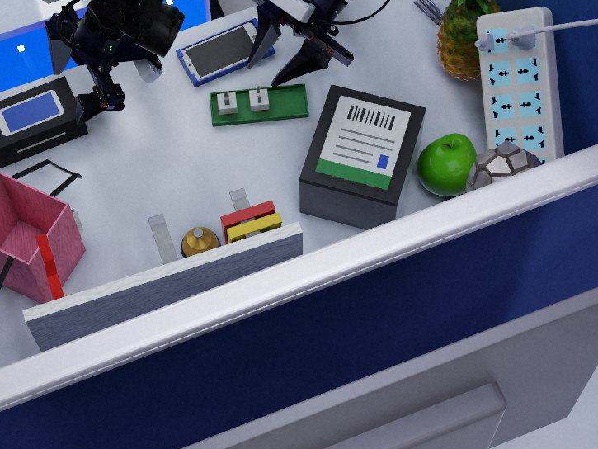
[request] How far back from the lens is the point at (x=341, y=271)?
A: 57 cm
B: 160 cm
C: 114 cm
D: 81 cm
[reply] C
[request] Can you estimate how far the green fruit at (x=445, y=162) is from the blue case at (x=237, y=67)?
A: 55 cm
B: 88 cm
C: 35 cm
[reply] C
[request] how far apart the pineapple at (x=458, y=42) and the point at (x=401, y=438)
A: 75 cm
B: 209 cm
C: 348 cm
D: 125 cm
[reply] A
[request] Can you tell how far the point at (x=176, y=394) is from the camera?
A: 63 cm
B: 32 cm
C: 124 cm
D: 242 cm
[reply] C
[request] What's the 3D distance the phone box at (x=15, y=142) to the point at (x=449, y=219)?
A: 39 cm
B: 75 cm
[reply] B
